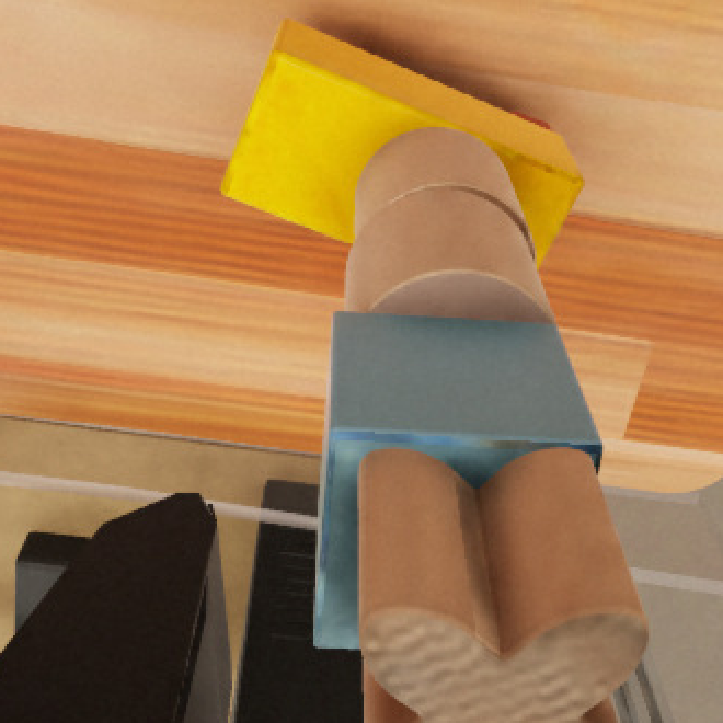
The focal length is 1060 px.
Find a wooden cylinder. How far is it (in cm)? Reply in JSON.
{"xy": [469, 272], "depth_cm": 13.3}
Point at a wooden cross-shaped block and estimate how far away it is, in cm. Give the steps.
Pixel: (507, 658)
Edges: (359, 629), (648, 629)
Apparent span = 648 - 359 = 289 px
Physical span ≈ 2.4 cm
Distance from the camera = focal length * physical span / apparent span = 1060 * 2.4 / 289 = 8.8 cm
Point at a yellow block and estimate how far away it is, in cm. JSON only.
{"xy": [307, 145], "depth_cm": 18.7}
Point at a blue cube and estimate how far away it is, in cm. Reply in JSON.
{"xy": [496, 397], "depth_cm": 11.8}
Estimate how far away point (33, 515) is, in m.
0.746
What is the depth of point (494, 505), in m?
0.108
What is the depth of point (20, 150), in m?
0.247
